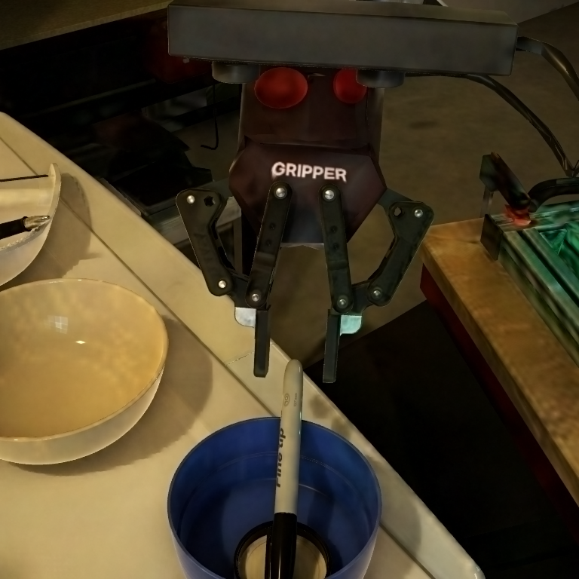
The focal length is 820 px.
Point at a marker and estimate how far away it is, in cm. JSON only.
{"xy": [294, 415], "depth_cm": 44.0}
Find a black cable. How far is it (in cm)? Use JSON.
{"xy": [561, 182], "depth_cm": 91.6}
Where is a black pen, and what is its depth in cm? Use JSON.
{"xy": [6, 231], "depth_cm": 58.6}
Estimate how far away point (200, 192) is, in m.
0.43
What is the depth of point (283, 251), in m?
2.41
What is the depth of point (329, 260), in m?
0.43
